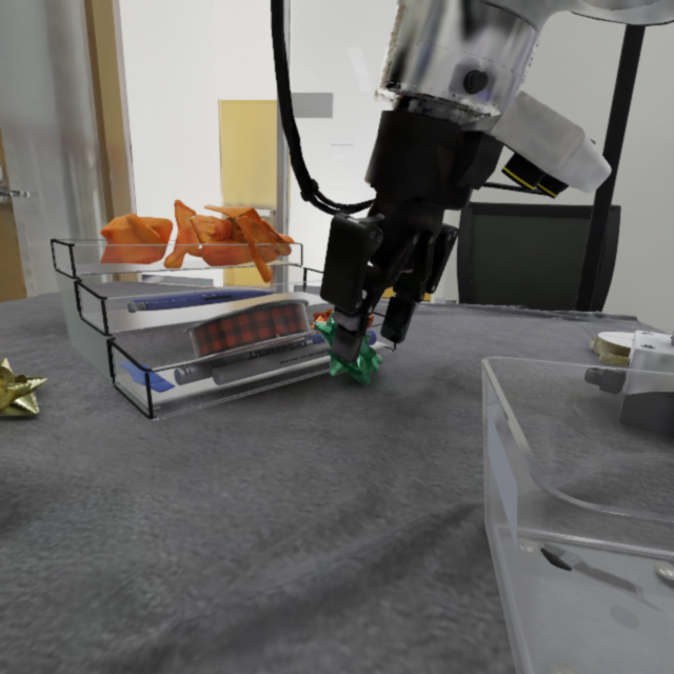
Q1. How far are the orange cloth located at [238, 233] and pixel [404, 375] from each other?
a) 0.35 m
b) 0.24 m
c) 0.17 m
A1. b

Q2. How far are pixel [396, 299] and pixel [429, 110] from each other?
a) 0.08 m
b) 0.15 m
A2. b

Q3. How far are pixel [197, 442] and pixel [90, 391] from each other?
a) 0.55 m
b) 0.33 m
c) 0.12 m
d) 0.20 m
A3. c

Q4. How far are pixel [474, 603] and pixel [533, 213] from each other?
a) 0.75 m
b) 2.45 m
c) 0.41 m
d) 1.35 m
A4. d

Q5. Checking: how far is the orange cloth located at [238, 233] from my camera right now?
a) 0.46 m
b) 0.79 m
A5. a

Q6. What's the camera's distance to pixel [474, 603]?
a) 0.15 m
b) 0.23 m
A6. a

